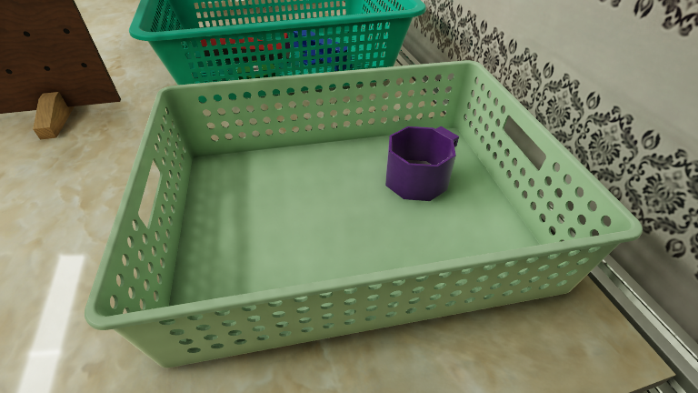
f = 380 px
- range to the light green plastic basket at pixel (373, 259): 0.318 m
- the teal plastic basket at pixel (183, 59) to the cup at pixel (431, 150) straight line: 0.305 m
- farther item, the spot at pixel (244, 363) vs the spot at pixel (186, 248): The spot at pixel (186, 248)
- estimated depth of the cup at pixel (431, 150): 0.394 m
